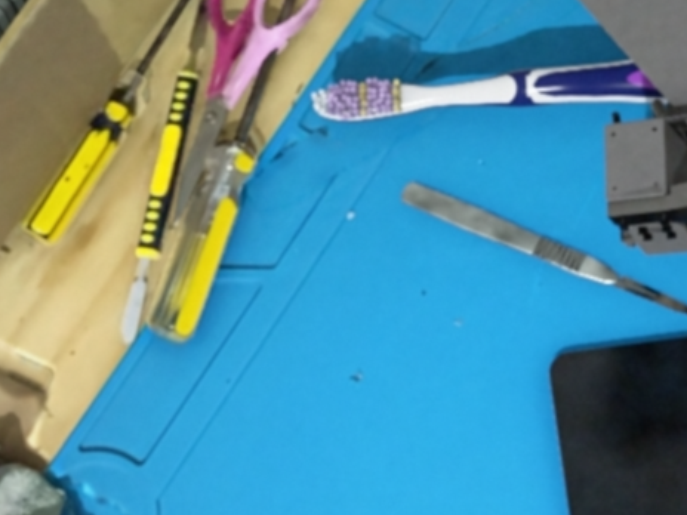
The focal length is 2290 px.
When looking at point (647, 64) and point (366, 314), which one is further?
point (366, 314)

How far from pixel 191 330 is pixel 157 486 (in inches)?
2.38

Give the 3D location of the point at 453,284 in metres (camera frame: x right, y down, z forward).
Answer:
(0.043, 0.011, 0.889)

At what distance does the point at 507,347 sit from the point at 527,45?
128 mm

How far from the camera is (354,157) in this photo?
2.988ft

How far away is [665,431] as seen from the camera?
854 millimetres

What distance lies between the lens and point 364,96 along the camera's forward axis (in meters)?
0.872

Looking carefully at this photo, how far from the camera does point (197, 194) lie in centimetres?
89.2

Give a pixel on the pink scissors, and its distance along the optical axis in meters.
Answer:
(242, 39), 0.926 meters

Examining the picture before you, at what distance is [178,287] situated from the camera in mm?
877

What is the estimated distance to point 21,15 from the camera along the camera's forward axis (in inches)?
32.80

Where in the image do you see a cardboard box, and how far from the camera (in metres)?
(3, 129), 0.862 metres

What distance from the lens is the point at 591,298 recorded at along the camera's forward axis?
2.892 ft

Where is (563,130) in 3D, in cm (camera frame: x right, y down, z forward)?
(8.7, -5.0, 90.6)

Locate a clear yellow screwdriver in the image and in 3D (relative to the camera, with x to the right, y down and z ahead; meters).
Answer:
[176,318], at (-0.063, 0.023, 0.874)

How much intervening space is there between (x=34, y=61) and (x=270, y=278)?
0.126 metres

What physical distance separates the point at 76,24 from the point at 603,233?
0.718 feet

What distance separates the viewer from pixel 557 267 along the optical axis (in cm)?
88.6

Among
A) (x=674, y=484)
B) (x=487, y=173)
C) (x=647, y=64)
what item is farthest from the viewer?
(x=487, y=173)
